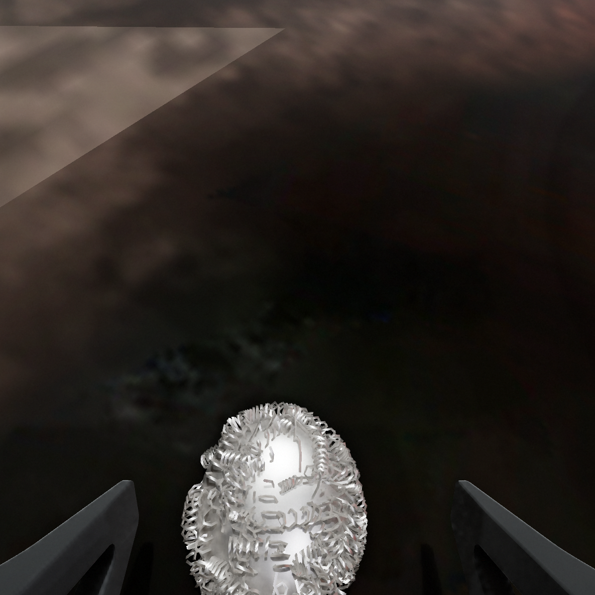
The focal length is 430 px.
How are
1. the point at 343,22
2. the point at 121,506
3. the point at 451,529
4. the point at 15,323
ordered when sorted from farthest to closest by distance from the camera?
the point at 343,22 > the point at 15,323 > the point at 451,529 > the point at 121,506

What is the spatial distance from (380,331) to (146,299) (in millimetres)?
95

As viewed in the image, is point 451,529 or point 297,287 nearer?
point 451,529

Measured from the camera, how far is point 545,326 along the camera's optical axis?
17.3 cm

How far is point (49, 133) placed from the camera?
210 mm

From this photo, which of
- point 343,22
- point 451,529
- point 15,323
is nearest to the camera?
point 451,529

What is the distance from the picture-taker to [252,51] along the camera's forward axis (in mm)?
236

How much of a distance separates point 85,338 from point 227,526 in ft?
0.29

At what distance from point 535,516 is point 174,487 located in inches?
4.79

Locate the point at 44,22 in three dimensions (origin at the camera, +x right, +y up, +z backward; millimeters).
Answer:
(-145, 158, -243)

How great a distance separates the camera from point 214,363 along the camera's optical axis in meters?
0.16

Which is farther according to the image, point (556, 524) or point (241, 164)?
point (241, 164)

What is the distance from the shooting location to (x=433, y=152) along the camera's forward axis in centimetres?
20.8

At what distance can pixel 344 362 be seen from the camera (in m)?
0.17

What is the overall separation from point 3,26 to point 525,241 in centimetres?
30.2

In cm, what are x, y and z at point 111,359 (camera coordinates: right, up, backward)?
(-7.1, -2.4, -16.4)

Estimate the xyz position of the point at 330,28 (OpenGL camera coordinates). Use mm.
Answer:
(19, 155, -245)

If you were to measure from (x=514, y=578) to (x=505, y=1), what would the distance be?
302 mm

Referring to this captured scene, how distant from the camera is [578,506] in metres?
0.15

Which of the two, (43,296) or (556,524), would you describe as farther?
(43,296)

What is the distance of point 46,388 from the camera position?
0.16 metres

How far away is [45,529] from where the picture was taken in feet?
0.46

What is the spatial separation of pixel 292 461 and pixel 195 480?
0.04 meters
